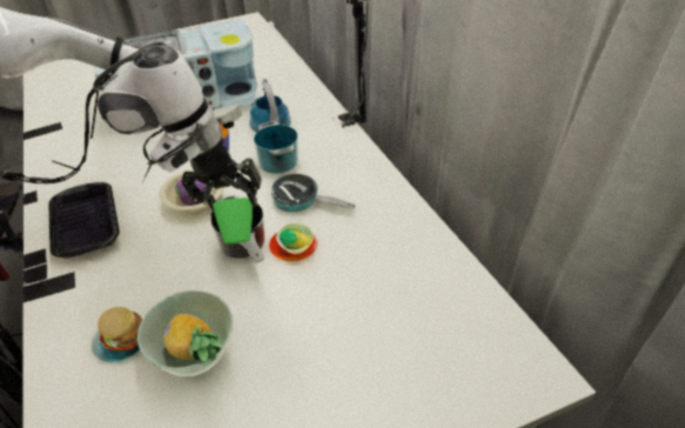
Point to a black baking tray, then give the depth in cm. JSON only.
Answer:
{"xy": [75, 232], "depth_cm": 123.5}

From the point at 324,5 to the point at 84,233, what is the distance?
4.057 ft

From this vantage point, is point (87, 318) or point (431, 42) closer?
point (87, 318)

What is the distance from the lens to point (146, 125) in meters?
0.861

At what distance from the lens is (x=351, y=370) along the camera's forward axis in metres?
0.972

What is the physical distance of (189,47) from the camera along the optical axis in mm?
1492

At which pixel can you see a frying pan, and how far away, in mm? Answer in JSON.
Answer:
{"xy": [328, 200], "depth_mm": 1272}

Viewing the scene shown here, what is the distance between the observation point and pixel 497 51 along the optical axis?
46.27 inches

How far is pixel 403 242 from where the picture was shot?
120.7cm

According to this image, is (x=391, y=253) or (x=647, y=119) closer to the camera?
(x=647, y=119)

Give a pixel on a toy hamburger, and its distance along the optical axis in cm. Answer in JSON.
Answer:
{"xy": [122, 319], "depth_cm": 96.8}

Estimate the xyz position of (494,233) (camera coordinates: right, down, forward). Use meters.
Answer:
(0.398, 0.051, 1.461)

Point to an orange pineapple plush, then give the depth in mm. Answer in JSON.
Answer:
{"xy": [195, 345], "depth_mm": 879}

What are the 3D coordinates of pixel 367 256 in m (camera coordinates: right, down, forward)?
(0.052, 0.093, 1.176)

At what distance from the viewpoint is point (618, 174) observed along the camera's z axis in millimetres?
988

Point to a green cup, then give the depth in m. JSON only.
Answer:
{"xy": [241, 218], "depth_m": 1.017}

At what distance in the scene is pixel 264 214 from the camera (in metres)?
1.279

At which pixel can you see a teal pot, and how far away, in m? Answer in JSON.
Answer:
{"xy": [273, 152], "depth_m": 1.323}

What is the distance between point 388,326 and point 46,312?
2.282 ft

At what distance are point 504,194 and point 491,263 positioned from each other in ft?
0.774

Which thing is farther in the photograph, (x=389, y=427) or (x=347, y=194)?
(x=347, y=194)

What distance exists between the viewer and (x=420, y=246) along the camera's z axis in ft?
3.934

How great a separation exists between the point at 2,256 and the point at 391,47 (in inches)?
73.72
